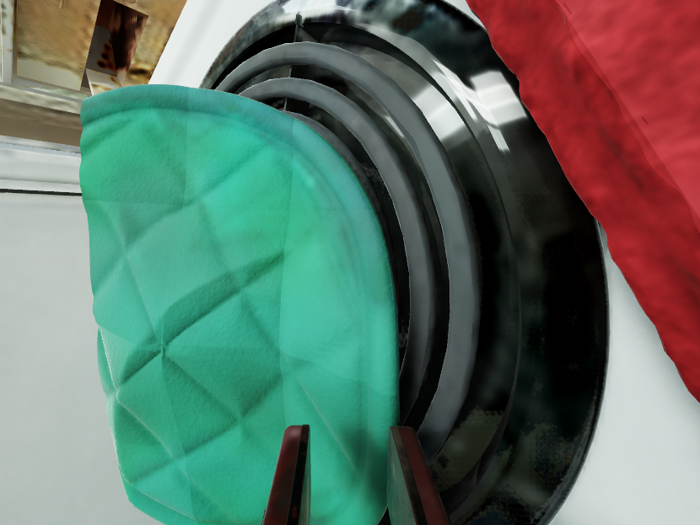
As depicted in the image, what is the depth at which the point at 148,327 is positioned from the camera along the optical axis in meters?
0.107

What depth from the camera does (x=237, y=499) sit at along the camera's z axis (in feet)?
0.413

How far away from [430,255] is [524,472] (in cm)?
5.6

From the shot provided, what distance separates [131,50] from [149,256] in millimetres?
1678

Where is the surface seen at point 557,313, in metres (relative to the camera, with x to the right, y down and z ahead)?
(0.046, 0.011, 0.072)

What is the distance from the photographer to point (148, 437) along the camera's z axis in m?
0.123

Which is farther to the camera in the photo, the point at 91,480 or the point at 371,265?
the point at 91,480

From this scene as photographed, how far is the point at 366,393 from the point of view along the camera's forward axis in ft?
0.286

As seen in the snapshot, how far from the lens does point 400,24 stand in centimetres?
8.5

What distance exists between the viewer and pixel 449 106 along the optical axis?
0.091m

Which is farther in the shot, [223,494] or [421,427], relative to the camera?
[223,494]

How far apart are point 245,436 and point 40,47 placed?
1700 millimetres

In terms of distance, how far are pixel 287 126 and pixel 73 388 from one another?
0.459 m

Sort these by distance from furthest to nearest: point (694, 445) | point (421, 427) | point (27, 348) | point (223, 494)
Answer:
point (27, 348) > point (223, 494) > point (421, 427) > point (694, 445)

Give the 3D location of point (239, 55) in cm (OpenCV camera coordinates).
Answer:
(-5.3, -10.0, 13.5)

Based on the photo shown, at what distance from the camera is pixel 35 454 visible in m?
0.332

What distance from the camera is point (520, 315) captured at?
0.077 metres
